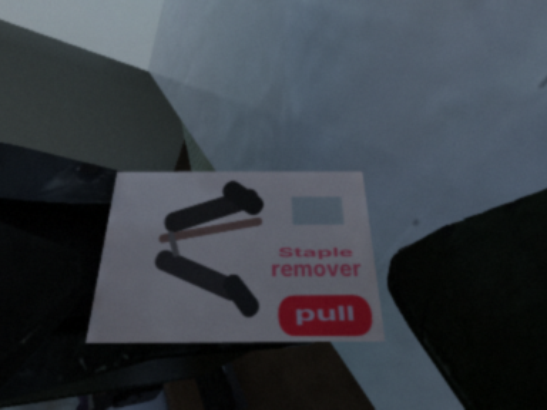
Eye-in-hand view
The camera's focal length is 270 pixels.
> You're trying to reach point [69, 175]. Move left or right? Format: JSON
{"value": "left"}
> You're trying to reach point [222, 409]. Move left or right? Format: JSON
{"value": "left"}
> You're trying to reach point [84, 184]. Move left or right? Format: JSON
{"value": "left"}
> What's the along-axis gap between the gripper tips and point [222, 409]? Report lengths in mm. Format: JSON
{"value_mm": 167}
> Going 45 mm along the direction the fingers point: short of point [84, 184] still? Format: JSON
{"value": false}
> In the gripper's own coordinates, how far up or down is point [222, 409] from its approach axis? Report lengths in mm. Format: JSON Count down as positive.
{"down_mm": 344}
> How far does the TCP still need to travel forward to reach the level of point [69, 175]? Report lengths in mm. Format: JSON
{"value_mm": 33}
